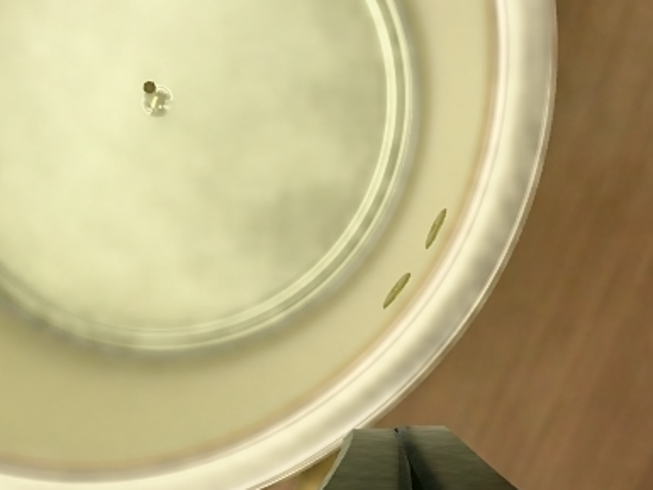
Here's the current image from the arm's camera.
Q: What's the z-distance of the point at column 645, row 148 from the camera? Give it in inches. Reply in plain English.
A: In this image, the depth of the point at column 645, row 148 is roughly 9.6 in.
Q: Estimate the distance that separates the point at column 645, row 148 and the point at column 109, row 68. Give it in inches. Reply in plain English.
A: Between the point at column 645, row 148 and the point at column 109, row 68, the distance is 5.1 in.
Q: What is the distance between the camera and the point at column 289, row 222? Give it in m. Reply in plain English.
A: In camera coordinates, the point at column 289, row 222 has a depth of 0.247 m.
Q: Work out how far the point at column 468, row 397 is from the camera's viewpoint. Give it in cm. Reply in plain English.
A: The point at column 468, row 397 lies at roughly 24.7 cm from the camera.
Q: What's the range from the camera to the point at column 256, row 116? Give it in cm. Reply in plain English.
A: From the viewpoint of this photo, the point at column 256, row 116 is 24.7 cm away.
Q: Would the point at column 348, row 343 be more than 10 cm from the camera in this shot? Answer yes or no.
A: yes
